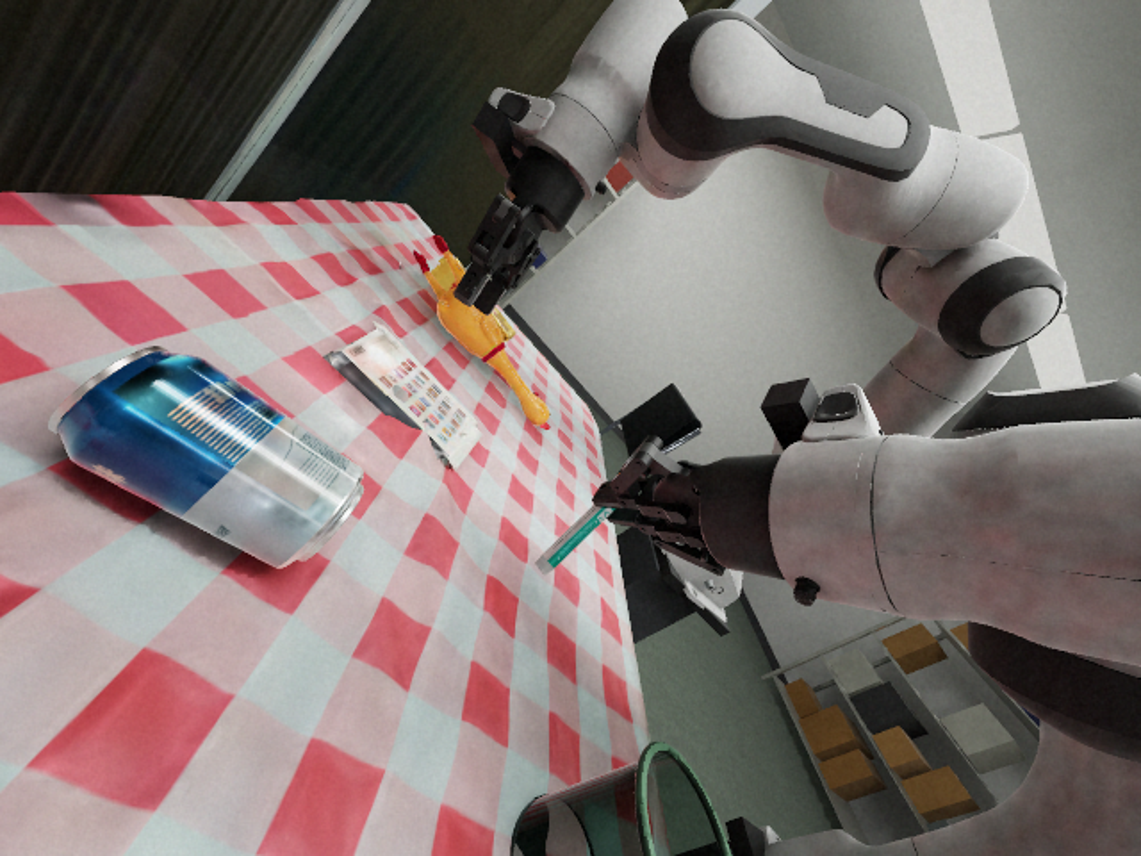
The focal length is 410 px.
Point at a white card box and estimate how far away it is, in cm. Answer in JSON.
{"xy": [371, 357], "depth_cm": 39.4}
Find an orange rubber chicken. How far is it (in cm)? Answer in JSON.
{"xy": [492, 353], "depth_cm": 61.2}
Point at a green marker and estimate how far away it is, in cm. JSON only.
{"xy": [594, 514], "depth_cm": 36.4}
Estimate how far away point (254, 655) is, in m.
0.19
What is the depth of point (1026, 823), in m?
0.31
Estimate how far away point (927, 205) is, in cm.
41.1
